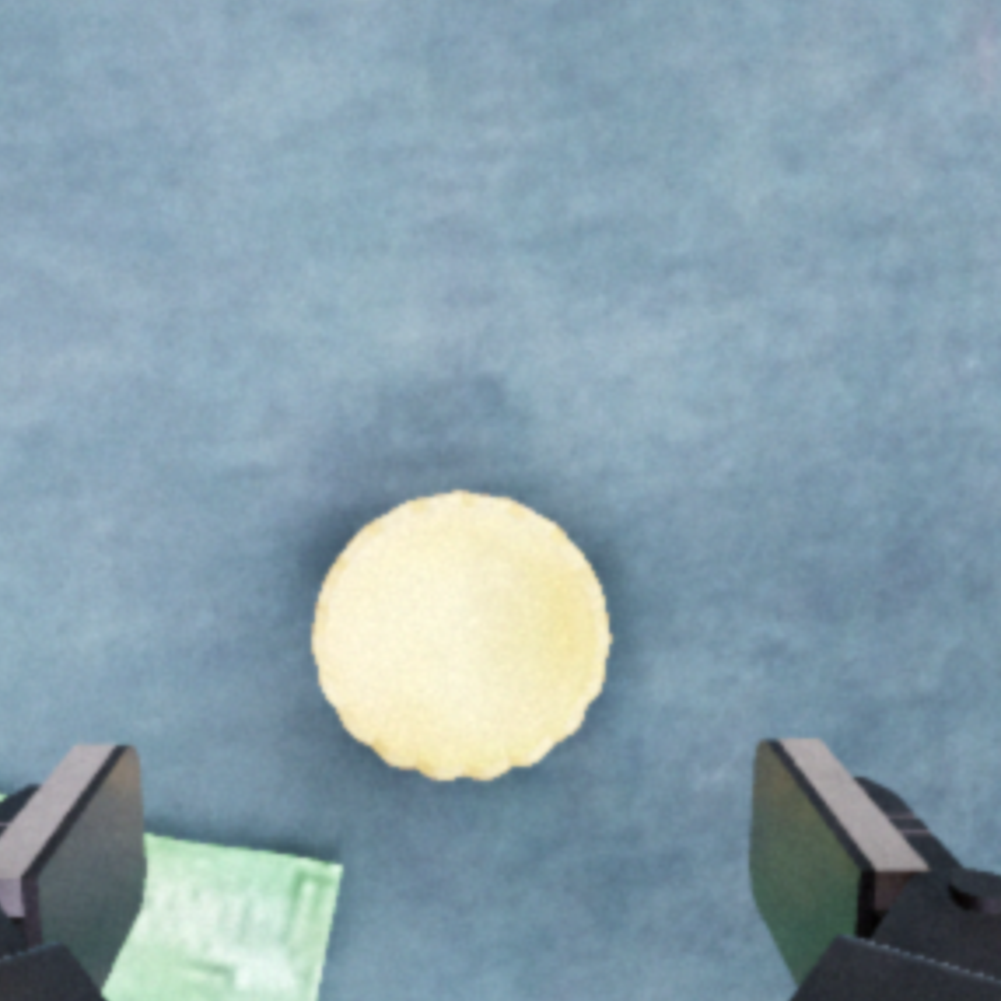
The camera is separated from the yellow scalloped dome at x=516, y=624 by 20.8 centimetres.
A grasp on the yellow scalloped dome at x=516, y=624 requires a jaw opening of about 4.7 centimetres.
